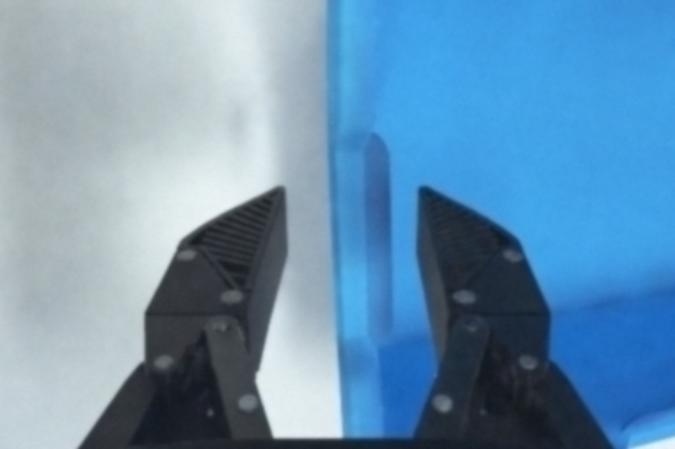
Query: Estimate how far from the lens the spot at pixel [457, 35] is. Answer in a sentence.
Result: The camera sees the spot at pixel [457, 35] at a depth of 263 mm.
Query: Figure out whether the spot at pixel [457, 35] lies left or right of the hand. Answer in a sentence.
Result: Compared with the jaws, the spot at pixel [457, 35] is off to the right.
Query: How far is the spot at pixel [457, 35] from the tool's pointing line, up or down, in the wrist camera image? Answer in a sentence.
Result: In the eye-in-hand camera, the up/down gap between the gripper's aim and the spot at pixel [457, 35] is 50 mm up.
